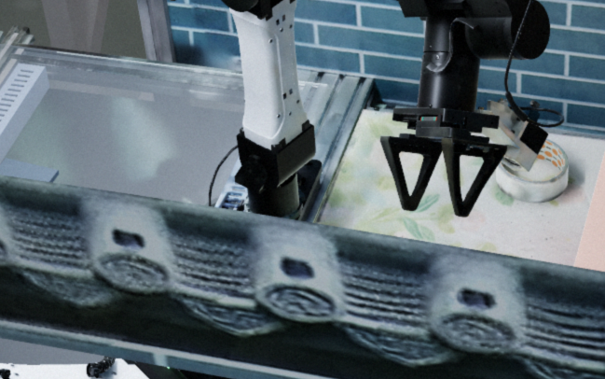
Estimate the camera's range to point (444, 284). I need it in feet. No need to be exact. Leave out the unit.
2
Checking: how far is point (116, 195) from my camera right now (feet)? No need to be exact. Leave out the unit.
2
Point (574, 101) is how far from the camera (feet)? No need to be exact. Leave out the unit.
7
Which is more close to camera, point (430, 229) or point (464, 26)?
point (464, 26)
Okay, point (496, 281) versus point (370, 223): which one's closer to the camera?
point (496, 281)
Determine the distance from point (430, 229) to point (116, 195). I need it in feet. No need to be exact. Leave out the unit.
4
